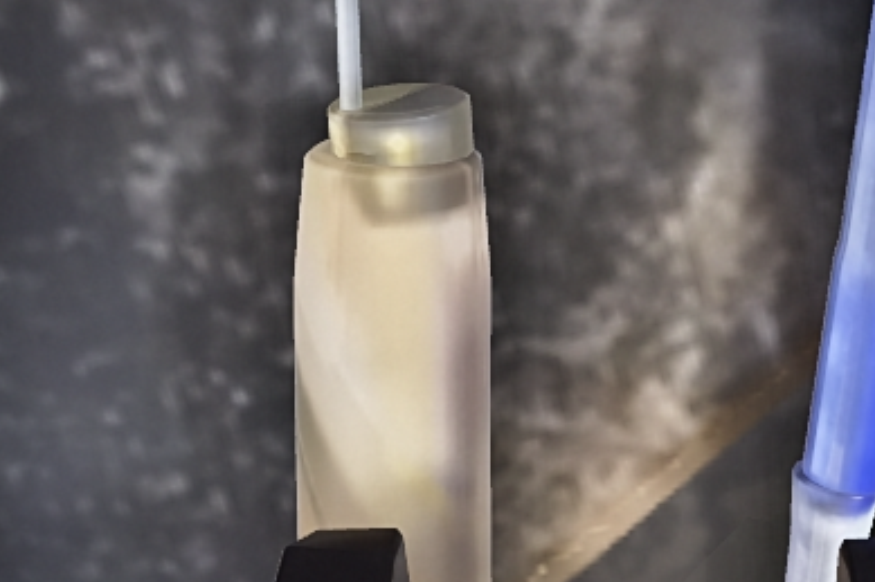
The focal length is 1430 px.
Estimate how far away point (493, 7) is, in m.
0.146
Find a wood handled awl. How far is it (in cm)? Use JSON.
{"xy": [361, 464], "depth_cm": 13.7}
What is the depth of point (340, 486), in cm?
13.8
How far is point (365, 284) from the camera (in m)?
0.133
